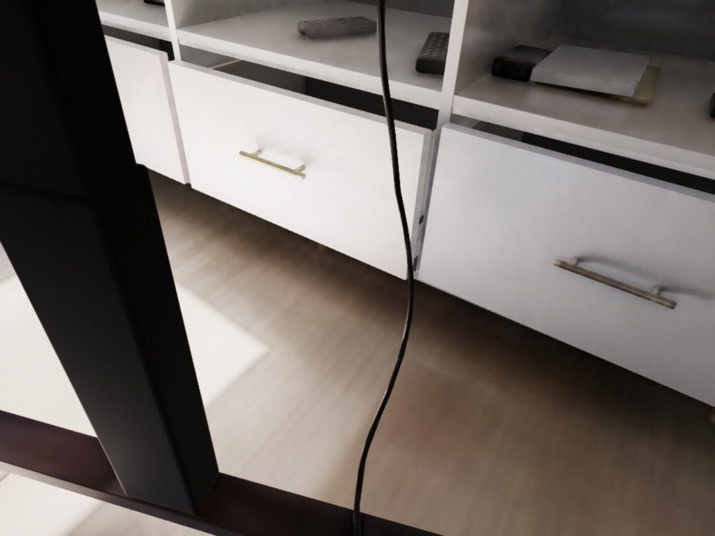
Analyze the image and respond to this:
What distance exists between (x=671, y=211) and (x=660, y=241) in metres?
0.039

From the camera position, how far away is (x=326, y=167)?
771mm

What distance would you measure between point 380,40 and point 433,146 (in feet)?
1.071

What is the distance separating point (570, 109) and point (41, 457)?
2.431 ft

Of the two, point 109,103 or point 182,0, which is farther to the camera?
point 182,0

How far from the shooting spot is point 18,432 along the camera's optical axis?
21.93 inches

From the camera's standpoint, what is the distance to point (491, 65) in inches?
27.91

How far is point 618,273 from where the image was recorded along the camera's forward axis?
1.970 feet

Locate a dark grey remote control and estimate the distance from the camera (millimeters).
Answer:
(369,27), 864 millimeters

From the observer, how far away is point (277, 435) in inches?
27.04

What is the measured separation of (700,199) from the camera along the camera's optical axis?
1.676 ft

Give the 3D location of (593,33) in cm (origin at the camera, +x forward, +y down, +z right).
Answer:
(89.1, -43.2, 43.6)

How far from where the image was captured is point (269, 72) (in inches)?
41.17

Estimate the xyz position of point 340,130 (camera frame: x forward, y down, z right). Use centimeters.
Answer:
(71.9, -20.4, -2.5)

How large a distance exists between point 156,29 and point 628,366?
957 mm

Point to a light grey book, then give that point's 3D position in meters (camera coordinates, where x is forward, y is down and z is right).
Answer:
[593,73], at (0.643, -0.259, 0.314)

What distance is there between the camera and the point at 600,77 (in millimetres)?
631

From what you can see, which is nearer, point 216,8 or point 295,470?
point 295,470

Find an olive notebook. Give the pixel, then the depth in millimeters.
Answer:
(644, 93), 634 millimeters

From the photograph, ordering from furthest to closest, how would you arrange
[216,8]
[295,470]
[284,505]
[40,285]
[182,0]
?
[216,8]
[182,0]
[295,470]
[284,505]
[40,285]
